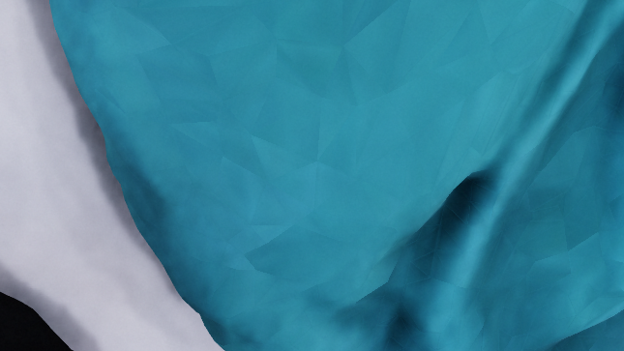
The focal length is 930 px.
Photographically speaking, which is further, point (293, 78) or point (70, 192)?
point (70, 192)

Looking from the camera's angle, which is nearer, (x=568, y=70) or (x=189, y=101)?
(x=189, y=101)

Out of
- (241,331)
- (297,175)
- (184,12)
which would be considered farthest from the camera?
(241,331)

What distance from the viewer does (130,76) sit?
14.3 centimetres

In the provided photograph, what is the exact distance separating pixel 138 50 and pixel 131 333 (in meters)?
0.080

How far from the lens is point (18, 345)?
147 mm

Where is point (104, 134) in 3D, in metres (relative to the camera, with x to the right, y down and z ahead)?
(-0.034, -0.007, 0.154)

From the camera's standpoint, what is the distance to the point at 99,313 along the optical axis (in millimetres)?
193

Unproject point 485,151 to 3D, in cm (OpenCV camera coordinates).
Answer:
(3.4, -0.5, 18.1)

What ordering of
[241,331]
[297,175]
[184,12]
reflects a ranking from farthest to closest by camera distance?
1. [241,331]
2. [297,175]
3. [184,12]

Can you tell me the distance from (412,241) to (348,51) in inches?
2.17

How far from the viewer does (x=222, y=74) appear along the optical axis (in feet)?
0.483

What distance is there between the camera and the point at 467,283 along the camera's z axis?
202 millimetres

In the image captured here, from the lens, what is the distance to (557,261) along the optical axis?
0.213 m

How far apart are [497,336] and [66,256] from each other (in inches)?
3.96

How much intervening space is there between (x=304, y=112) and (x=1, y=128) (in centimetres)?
5.2

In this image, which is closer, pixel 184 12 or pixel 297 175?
pixel 184 12

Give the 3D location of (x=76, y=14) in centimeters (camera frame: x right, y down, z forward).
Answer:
(-3.5, -2.4, 13.7)

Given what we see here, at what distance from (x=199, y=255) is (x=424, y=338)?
6.3 cm

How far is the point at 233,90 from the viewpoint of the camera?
0.149m

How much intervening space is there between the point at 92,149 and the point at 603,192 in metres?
0.114

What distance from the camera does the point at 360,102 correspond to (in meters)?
0.160

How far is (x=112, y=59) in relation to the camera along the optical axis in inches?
5.54
